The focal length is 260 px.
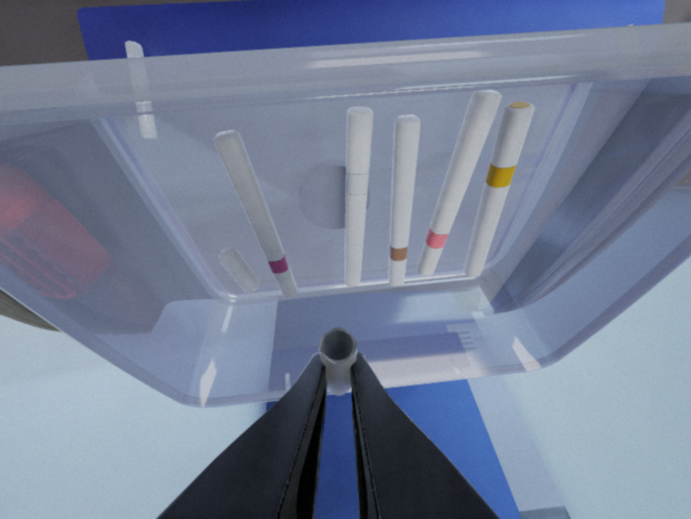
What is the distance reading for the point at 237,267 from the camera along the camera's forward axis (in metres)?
0.180

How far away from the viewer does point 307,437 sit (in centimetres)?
6.3

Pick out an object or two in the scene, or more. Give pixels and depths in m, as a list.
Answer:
- white marker (354, 240): 0.172 m

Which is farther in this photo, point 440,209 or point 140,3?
point 440,209

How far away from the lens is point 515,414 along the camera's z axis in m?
0.243

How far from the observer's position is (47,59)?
0.118 metres

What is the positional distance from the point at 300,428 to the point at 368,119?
0.408 feet

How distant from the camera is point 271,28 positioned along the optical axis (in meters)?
0.066

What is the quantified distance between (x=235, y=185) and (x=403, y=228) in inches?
4.06

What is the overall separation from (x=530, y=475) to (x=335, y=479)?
0.159 meters

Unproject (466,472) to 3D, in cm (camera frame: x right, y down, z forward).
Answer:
(9.9, 17.3, 21.2)

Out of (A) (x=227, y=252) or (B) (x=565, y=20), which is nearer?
(B) (x=565, y=20)

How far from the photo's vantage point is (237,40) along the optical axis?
6.6 centimetres

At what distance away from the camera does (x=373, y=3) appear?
0.218ft

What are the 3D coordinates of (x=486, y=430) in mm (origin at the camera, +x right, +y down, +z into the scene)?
(126, 153, 233)

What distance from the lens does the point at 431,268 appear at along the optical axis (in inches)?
7.84

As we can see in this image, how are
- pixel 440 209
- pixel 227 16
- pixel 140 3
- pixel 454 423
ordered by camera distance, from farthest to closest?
pixel 454 423, pixel 440 209, pixel 140 3, pixel 227 16

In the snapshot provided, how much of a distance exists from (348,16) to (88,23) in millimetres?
64
